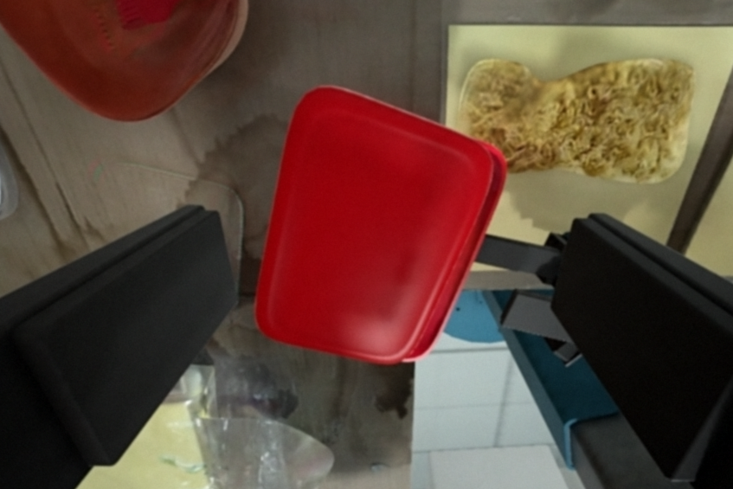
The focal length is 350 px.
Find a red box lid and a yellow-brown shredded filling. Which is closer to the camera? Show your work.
Red box lid: at (401, 188), depth ≈ 19.6 cm
Yellow-brown shredded filling: at (530, 120), depth ≈ 28.7 cm
Comparison: 19.6 < 28.7
Closer to the camera: red box lid
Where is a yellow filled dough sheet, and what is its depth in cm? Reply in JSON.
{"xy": [542, 46], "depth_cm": 27.0}
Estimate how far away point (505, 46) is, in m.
0.269
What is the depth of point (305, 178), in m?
0.191
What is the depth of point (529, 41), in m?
0.268
